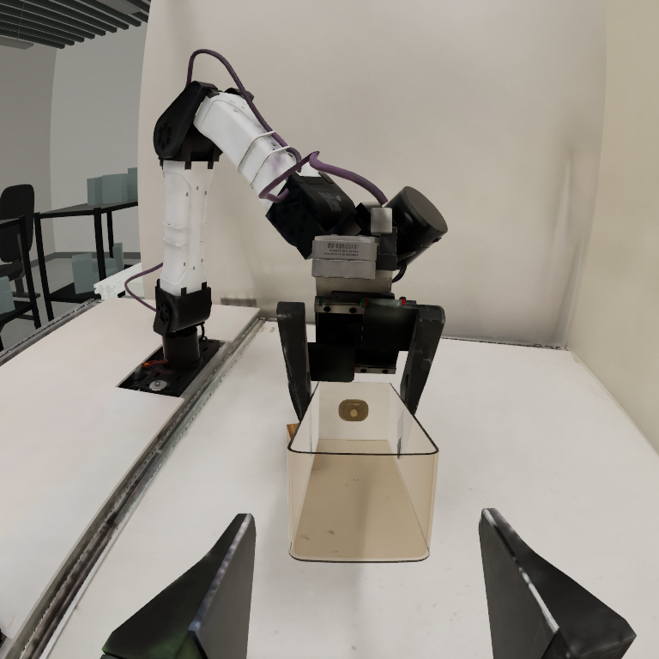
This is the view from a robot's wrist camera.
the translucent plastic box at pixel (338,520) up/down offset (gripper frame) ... Down: 13 mm.
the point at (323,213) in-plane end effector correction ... Left: 34 mm and up: 160 mm.
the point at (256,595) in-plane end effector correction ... Left: 90 mm and down: 163 mm.
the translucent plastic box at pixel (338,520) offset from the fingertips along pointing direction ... 31 mm.
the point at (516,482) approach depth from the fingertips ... 265 mm.
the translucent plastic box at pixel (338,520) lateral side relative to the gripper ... Left.
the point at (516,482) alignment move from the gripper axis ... Right: 193 mm and down: 146 mm.
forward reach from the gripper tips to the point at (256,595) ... 110 mm.
